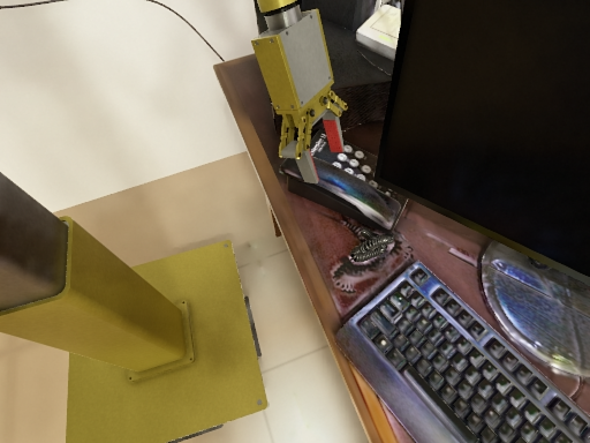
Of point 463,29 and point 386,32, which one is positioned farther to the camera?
point 386,32

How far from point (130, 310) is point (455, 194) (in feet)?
1.974

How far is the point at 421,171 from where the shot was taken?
44.8 cm

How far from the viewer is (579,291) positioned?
492 millimetres

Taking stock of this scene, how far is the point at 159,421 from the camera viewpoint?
2.823 feet

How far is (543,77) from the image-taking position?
0.899 ft

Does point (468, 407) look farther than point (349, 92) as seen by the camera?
No

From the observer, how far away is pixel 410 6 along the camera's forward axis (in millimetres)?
291

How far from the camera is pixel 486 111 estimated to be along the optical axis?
1.069 ft

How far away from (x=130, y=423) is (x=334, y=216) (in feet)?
2.467

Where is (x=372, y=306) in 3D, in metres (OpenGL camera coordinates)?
(0.111, -0.121, -0.493)

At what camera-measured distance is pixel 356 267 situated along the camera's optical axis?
1.784 feet

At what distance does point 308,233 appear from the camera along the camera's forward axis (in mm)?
578

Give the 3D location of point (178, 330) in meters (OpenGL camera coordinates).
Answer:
(-0.308, -0.287, -0.908)

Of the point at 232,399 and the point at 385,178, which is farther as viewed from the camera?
the point at 232,399

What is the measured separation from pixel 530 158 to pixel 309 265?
325mm

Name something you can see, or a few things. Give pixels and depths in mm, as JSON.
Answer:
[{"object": "black handset", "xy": [332, 181], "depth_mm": 543}]

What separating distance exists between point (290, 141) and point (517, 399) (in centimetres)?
43.2
